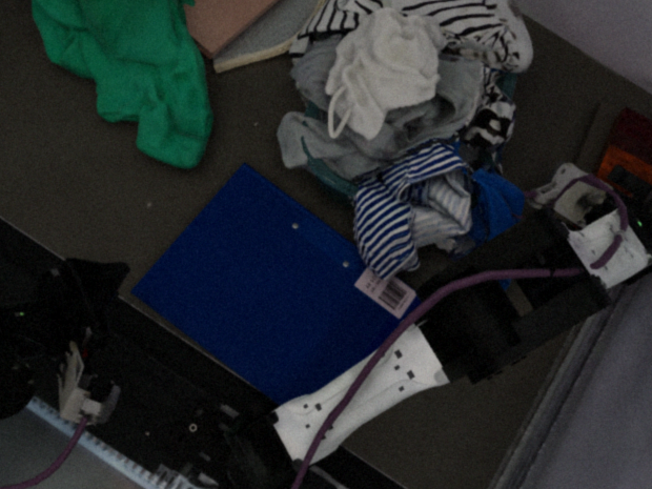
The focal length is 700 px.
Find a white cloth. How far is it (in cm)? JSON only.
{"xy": [394, 78], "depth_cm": 81.1}
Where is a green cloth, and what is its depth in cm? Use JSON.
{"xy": [139, 34], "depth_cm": 88.2}
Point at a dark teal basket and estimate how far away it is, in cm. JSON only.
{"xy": [339, 188], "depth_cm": 85.3}
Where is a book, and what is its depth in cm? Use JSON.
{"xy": [590, 142], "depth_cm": 100.7}
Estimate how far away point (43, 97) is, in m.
0.937
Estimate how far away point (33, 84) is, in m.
0.940
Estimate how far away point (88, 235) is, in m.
0.890
